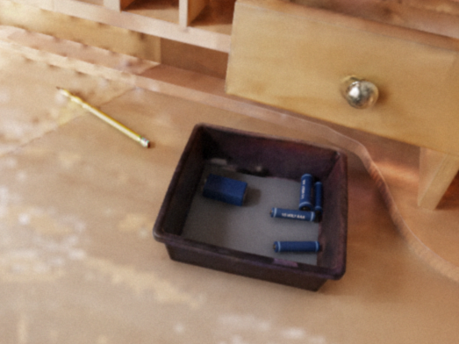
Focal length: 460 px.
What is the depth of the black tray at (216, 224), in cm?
43.2
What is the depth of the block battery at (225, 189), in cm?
50.3
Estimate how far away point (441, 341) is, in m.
0.404
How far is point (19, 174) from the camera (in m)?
0.515
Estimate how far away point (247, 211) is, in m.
0.494
